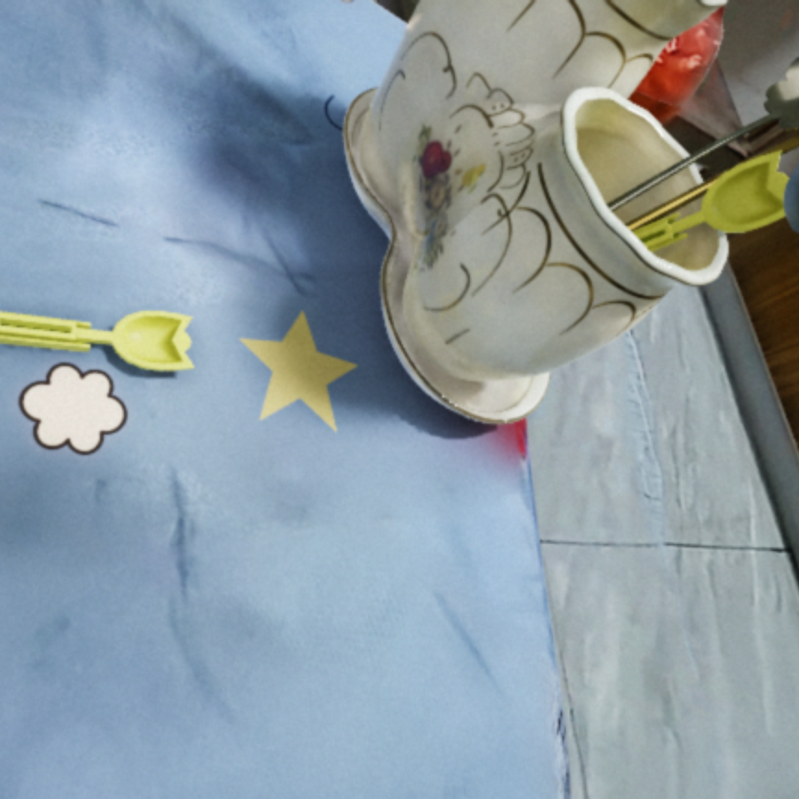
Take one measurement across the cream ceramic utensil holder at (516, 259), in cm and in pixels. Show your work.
Actual size ≈ 14.0 cm
Opposite edges: (373, 190), (689, 190)
Size in the image = 689 − 373 = 316 px
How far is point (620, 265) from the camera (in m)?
0.203
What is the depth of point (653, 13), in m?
0.205
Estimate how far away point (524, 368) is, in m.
0.252
